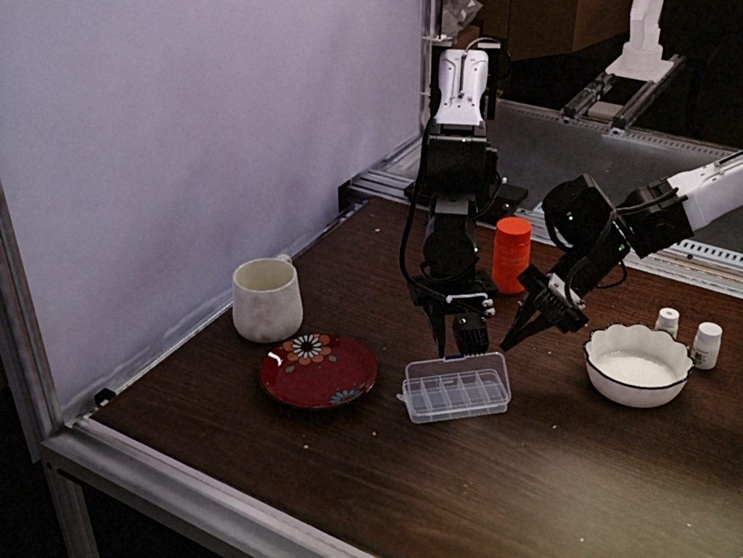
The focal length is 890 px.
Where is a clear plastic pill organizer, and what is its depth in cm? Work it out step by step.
Location: (450, 388)
Edges: (448, 356), (457, 418)
Span in pixels = √((457 - 448)² + (418 - 356)²) = 63 px
Actual span ≈ 7.9 cm
Depth = focal length · actual span / span in pixels = 890 · 7.9 / 63 = 111.6 cm
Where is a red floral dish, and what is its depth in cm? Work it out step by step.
Location: (290, 381)
Edges: (259, 372), (379, 372)
Span in pixels = 379 - 259 = 120 px
Actual span ≈ 15.9 cm
Depth = focal length · actual span / span in pixels = 890 · 15.9 / 120 = 117.9 cm
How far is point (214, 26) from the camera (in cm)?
123.9
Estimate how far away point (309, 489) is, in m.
1.034
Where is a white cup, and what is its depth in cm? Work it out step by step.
Location: (260, 318)
Edges: (258, 259), (272, 342)
Span in pixels = √((272 - 258)² + (342 - 259)²) = 84 px
Actual span ≈ 12.4 cm
Depth = focal length · actual span / span in pixels = 890 · 12.4 / 84 = 131.4 cm
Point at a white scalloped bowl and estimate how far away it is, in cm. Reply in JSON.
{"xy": [630, 362], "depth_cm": 121.3}
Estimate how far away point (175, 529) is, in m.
1.048
